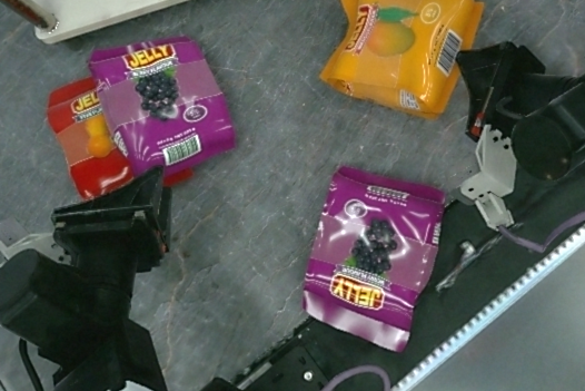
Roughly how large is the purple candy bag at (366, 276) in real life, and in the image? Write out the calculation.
True size ≈ 18.6 cm
Endpoints: (351, 332), (394, 179)
Size in pixels = √((394 - 351)² + (332 - 179)²) = 159 px
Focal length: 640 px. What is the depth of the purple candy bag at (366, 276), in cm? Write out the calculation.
Depth = focal length · true size / size in pixels = 640 · 18.6 / 159 = 74.9 cm
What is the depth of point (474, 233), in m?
0.765
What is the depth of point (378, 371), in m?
0.652
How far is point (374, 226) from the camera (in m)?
0.728
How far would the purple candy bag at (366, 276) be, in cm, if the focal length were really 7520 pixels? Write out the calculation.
Depth = focal length · true size / size in pixels = 7520 · 18.6 / 159 = 879.7 cm
